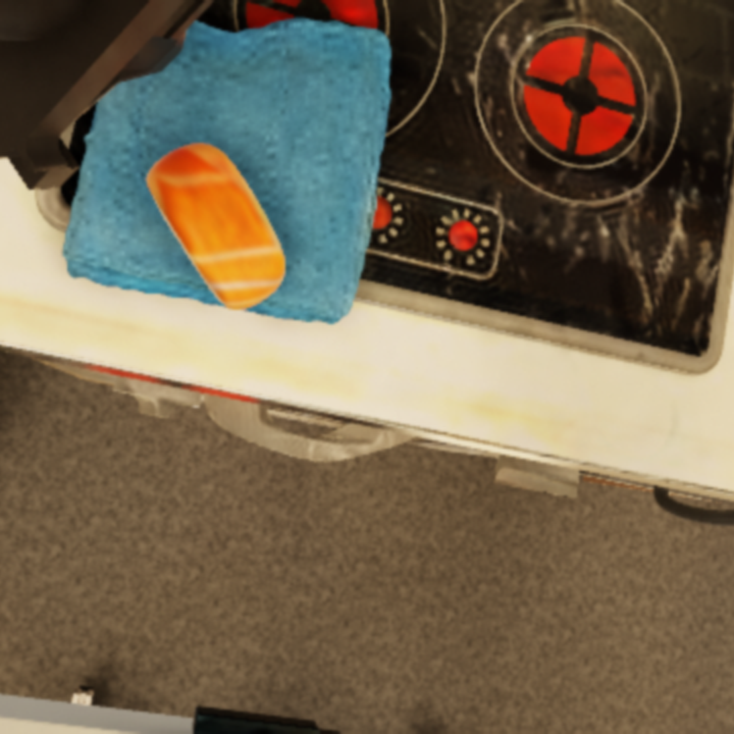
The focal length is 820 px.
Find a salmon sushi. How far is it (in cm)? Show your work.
Location: (211, 211)
Endpoints: (173, 151), (266, 297)
Size in the image = √((266 − 173)² + (297 − 151)²) = 173 px
Actual size ≈ 5.8 cm
Distance from the camera = focal length × actual size / size in the image = 820 × 5.8 / 173 = 27.5 cm
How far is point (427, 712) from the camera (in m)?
1.003
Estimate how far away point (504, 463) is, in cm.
38.2
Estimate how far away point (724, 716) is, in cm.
107.8
